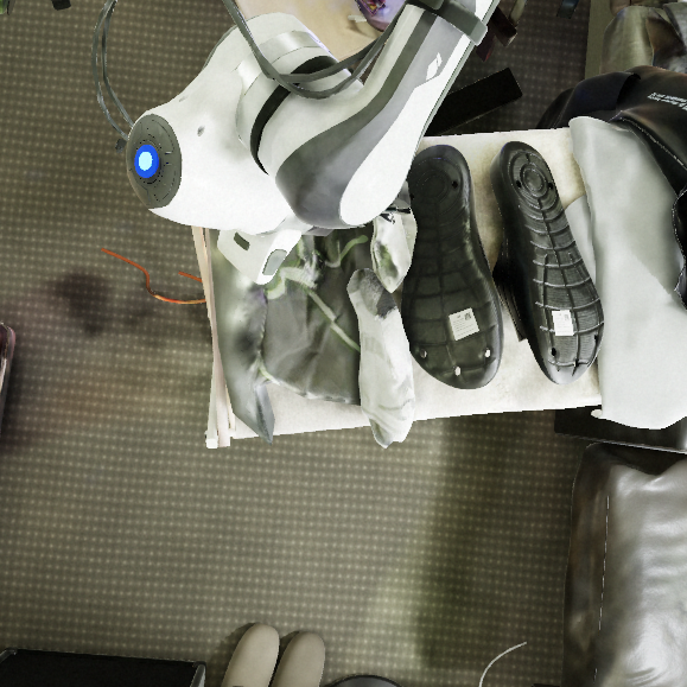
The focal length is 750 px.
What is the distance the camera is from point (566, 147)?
3.119 ft

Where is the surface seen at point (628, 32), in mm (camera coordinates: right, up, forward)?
(601, 656, 1590)

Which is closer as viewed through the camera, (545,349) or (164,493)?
(545,349)

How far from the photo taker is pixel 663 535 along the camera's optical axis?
60.11 inches

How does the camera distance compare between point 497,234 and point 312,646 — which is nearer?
point 497,234

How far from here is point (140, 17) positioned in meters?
1.984

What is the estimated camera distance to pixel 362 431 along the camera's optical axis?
6.335 ft

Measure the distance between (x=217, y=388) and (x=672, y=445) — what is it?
2.773 ft

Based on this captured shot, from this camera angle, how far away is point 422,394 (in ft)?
3.001

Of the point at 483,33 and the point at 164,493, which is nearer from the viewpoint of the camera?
the point at 483,33

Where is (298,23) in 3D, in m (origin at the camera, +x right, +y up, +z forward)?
(-0.034, 0.243, 0.569)

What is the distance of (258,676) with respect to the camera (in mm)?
1803

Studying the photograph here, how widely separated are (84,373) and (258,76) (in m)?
1.511

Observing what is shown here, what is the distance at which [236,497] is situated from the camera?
6.232 feet

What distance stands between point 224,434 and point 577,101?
0.706 m

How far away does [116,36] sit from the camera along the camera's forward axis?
1.976 m

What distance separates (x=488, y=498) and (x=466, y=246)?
1.209m

